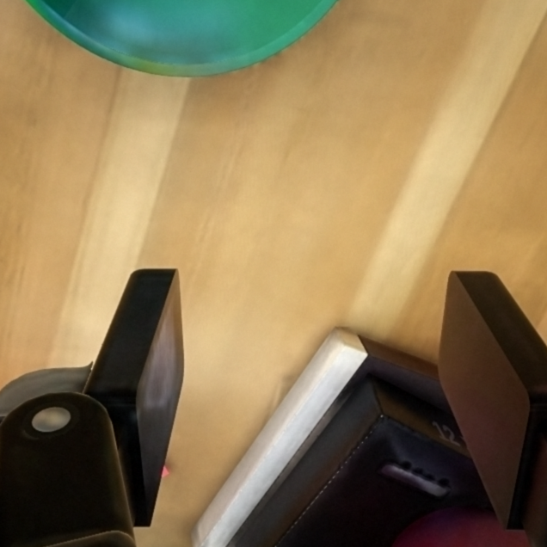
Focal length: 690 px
> Looking at this photo, what's the depth of pixel (33, 169)?
approximately 28.4 centimeters
> Judge whether pixel (446, 109) lies more than 15 centimeters away from the camera. (yes/no)
yes
> Taking 50 centimeters as the threshold, is pixel (304, 296) beyond it from the camera? (yes/no)
no
> Check: pixel (142, 385) nearer than 6 centimeters to camera? (yes/no)
no
> Roughly how far is pixel (446, 109) from pixel (142, 385) in the actual scene?
approximately 24.7 centimeters
> From where this photo was taken, how far away is pixel (245, 481)?
approximately 36.2 centimeters
